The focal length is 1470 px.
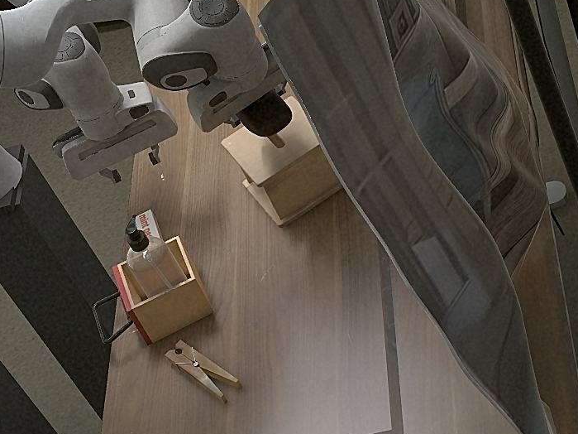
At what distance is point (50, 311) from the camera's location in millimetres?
2999

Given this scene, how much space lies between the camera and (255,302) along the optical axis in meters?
2.38

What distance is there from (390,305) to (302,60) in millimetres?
891

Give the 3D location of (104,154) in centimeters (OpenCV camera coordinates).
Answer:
(-31.2, -10.6, 248.1)

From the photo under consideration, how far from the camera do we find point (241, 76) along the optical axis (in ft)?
7.26

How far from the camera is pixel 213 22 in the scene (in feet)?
6.91

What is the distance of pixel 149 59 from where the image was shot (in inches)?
84.64

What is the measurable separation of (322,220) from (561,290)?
45.6 centimetres

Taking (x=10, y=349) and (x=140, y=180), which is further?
(x=10, y=349)

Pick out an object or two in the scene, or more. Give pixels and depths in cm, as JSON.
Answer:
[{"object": "red fronted drawer", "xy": [169, 307], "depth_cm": 236.5}]

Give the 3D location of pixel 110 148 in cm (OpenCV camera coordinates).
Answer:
(-30.2, -11.5, 247.7)

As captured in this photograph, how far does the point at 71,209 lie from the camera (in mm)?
4132

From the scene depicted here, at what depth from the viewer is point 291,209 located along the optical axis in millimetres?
2477

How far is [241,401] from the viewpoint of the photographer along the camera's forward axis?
7.385ft

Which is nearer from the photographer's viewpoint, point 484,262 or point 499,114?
point 484,262

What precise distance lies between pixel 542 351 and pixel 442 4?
56.8 cm

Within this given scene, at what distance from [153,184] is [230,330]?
42.6 centimetres

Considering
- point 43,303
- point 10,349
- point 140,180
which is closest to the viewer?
point 140,180
